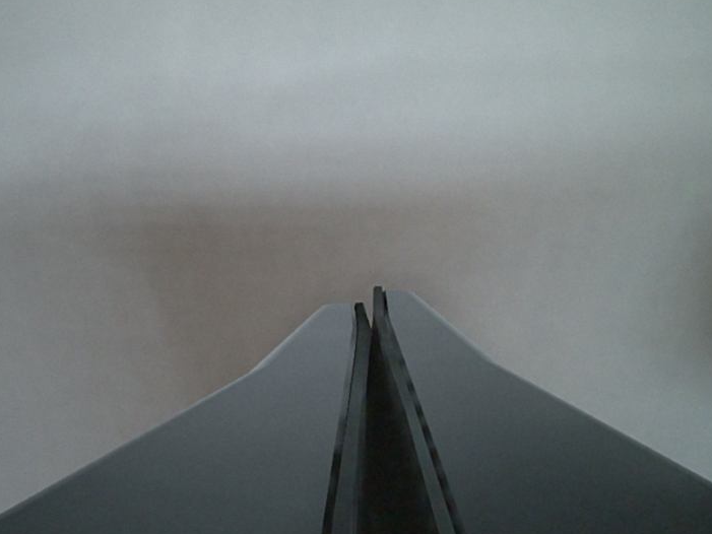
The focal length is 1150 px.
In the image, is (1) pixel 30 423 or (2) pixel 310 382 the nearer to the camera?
(2) pixel 310 382

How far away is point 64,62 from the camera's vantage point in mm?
114

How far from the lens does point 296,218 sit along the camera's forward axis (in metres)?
0.129

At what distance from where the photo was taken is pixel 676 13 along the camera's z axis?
10.8 centimetres

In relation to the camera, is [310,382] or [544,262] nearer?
[310,382]

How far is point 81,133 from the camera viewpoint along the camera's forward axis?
0.397 feet

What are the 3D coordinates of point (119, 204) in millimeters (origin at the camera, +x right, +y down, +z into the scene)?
(-27, -7, 129)

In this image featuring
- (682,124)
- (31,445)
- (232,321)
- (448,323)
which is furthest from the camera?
(31,445)

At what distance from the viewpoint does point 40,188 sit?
0.127m

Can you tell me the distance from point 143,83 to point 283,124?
0.049 feet

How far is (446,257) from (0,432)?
0.071 metres

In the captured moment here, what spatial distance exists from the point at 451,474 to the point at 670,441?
0.109 meters

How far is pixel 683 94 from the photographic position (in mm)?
115

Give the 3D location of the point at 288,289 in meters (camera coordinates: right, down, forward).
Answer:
(-0.008, 0.003, 0.138)

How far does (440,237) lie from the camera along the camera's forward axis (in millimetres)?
131

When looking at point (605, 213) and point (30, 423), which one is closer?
point (605, 213)

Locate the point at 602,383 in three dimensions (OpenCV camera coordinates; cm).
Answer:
(3.2, 1.5, 14.9)

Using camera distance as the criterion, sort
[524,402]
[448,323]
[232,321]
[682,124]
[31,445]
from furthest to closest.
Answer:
1. [31,445]
2. [232,321]
3. [682,124]
4. [448,323]
5. [524,402]

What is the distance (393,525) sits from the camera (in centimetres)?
9.9

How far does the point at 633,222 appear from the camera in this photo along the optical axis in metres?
0.128

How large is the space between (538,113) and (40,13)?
0.051 metres

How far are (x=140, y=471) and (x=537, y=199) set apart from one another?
0.078 m

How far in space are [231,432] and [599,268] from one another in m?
0.079
